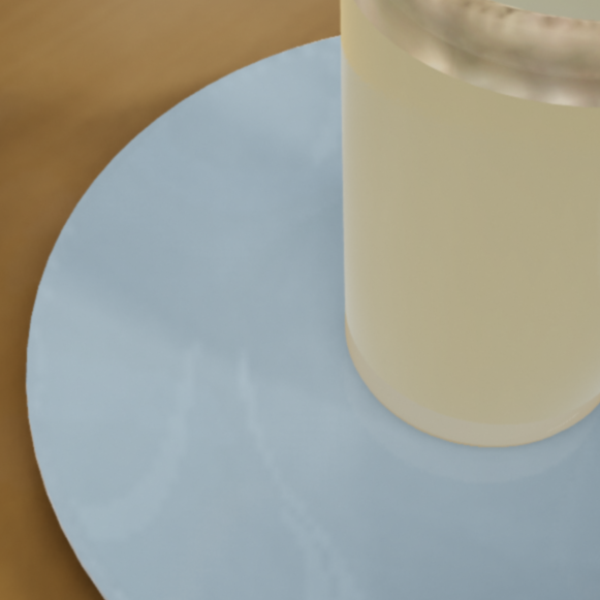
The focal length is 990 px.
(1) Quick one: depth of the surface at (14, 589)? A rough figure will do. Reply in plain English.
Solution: In this image, the depth of the surface at (14, 589) is roughly 16 centimeters.
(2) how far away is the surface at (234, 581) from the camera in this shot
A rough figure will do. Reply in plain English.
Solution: The surface at (234, 581) lies at roughly 15 centimeters from the camera.
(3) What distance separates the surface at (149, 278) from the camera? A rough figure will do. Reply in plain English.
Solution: The surface at (149, 278) lies at roughly 18 centimeters from the camera.
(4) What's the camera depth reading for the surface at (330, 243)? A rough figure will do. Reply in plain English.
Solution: The camera is separated from the surface at (330, 243) by 20 centimeters.
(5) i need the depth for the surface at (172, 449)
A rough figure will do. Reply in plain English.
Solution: The picture puts the surface at (172, 449) at a depth of 16 centimeters.
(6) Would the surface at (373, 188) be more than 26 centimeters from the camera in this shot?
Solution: No
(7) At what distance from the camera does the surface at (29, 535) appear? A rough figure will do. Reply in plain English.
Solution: The z-distance from the camera to the surface at (29, 535) is 16 centimeters.
